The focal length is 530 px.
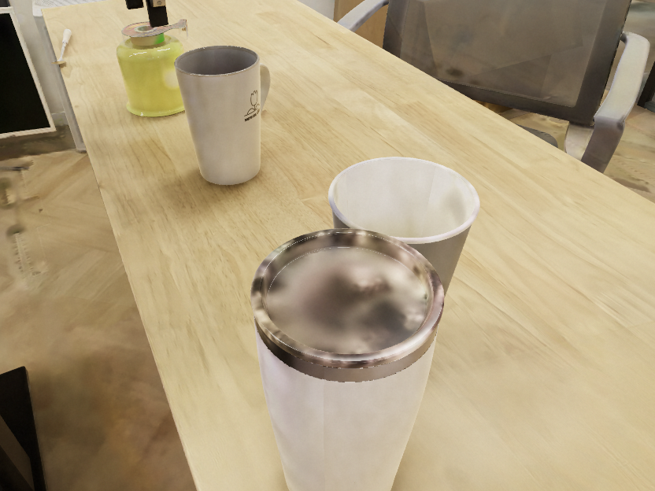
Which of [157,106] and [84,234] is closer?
[157,106]

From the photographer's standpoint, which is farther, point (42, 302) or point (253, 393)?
point (42, 302)

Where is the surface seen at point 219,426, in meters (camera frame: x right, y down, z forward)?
(-0.073, 0.121, 0.350)

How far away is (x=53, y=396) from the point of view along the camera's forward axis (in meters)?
1.149

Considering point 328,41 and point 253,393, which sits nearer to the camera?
point 253,393

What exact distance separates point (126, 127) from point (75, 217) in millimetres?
1125

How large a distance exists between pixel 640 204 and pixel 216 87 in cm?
44.7

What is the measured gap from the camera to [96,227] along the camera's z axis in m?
1.631

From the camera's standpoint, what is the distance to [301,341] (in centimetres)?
21.2

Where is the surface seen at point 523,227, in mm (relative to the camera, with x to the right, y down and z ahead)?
(192, -17, 523)

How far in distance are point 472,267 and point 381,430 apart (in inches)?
10.78

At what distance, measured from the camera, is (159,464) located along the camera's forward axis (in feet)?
3.387

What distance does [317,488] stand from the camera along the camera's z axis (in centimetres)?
27.2

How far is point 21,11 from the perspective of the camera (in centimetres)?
188.3

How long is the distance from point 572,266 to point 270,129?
1.300ft

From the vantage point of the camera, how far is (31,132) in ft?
6.175

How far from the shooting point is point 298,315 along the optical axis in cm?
22.3
